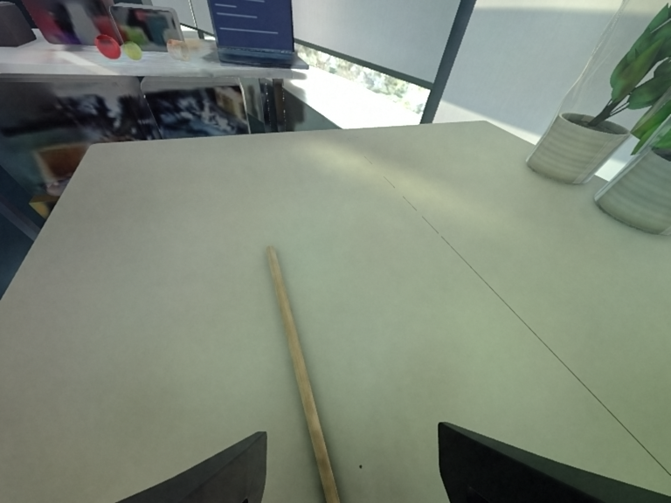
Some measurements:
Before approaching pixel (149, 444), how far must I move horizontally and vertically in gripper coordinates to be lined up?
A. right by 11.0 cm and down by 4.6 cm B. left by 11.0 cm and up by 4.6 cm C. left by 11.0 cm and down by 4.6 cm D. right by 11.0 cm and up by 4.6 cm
C. left by 11.0 cm and down by 4.6 cm

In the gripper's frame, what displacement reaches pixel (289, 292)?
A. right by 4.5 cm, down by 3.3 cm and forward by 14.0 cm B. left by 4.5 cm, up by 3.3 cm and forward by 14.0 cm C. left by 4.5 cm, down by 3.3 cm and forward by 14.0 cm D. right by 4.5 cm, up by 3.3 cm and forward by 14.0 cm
B. left by 4.5 cm, up by 3.3 cm and forward by 14.0 cm

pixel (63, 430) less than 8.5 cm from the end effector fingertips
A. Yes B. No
B. No

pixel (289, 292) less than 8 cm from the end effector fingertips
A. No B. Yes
A. No

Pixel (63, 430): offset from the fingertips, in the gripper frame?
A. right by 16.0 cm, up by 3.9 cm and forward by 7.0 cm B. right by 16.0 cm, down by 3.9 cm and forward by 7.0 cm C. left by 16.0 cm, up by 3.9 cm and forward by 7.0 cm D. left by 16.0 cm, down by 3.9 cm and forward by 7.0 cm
D. left by 16.0 cm, down by 3.9 cm and forward by 7.0 cm

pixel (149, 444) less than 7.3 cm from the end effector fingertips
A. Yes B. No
B. No

